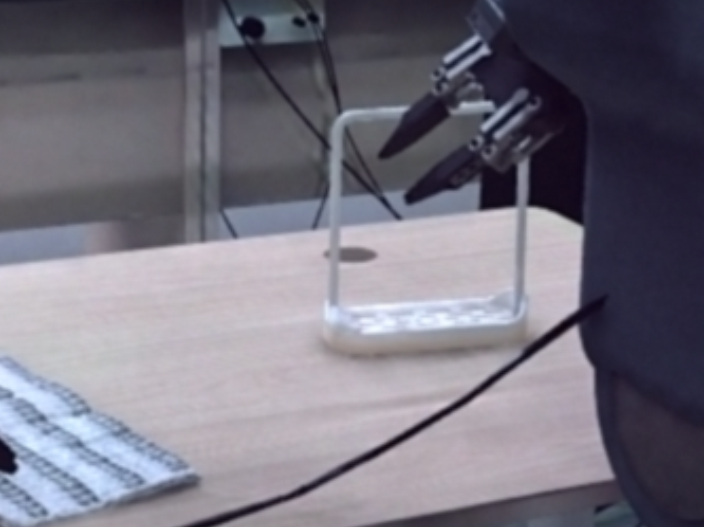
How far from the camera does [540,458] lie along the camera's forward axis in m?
1.22

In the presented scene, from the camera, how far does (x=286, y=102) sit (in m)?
2.97

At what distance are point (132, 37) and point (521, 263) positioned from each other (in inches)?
58.91

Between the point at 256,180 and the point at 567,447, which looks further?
the point at 256,180

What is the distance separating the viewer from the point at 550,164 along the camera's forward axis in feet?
9.01

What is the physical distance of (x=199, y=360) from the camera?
138.4 cm

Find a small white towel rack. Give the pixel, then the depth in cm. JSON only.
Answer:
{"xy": [440, 320], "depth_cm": 144.6}

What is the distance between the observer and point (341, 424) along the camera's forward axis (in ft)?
4.17

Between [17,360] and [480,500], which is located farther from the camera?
[17,360]

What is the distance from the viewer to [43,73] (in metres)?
2.77

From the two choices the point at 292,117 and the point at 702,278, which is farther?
the point at 292,117

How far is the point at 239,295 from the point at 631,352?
72.7 centimetres

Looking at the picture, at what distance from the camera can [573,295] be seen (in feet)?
5.12

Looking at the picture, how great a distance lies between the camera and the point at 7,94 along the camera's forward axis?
275.4 cm

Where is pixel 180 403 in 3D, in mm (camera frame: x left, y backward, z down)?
(123, -1301, 100)

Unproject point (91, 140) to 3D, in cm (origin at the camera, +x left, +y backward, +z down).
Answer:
(40.8, -283.6, -19.3)

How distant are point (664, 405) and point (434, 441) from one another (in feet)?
1.39

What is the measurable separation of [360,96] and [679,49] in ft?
7.62
